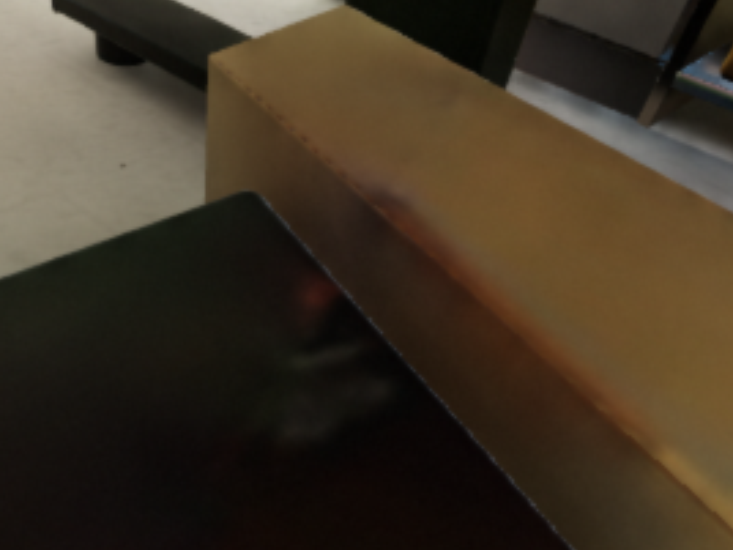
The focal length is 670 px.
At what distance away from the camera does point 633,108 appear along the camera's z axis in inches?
23.99

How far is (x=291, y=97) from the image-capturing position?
21.1 centimetres

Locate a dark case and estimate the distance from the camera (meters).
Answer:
[214,461], 0.120 meters

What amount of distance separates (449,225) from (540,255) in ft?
0.071

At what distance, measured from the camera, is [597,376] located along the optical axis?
0.135 metres

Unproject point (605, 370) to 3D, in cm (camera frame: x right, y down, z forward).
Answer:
(4.5, 2.0, 13.7)

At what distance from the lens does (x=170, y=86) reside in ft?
1.724

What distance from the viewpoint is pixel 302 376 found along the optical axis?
14.3 cm

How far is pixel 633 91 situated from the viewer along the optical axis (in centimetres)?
60.6

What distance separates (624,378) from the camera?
13.6 centimetres

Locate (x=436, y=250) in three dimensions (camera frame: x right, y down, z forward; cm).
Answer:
(1.4, -0.3, 16.0)

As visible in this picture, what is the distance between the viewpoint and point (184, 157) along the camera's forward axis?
0.446 meters

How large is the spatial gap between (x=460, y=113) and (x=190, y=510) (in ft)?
0.500
